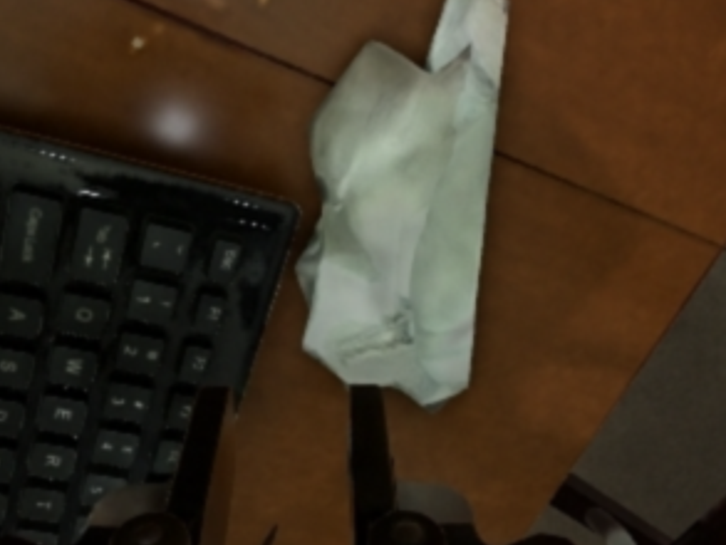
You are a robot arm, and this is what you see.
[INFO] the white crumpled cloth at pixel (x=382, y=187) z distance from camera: 26 centimetres.
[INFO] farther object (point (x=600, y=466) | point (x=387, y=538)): Point (x=600, y=466).
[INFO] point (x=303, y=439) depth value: 31 centimetres.
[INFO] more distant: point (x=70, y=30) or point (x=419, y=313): Point (x=419, y=313).
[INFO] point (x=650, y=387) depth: 141 centimetres.
